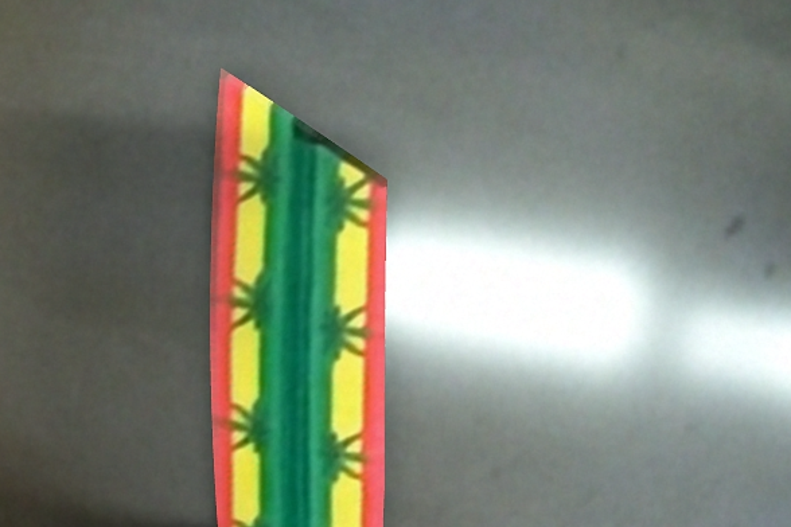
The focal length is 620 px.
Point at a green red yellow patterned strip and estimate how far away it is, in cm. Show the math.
Location: (291, 206)
Opposite edges: (211, 408), (384, 410)
Size in pixels = √((384 - 211)² + (410 - 408)²) = 173 px
True size ≈ 4.7 cm
Distance = focal length × true size / size in pixels = 620 × 4.7 / 173 = 16.8 cm
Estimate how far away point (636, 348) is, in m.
0.161
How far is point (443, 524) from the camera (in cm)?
16.3
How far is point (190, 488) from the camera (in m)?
0.163
